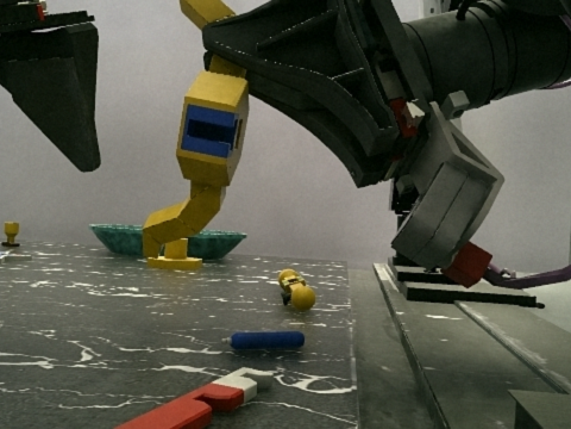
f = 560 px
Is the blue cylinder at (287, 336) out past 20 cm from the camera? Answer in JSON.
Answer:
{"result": true}
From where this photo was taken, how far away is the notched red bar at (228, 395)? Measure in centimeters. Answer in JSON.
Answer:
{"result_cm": 20.5}
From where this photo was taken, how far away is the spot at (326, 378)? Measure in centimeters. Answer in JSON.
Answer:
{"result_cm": 25.6}
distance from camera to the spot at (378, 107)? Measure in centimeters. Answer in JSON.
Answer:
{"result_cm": 28.0}
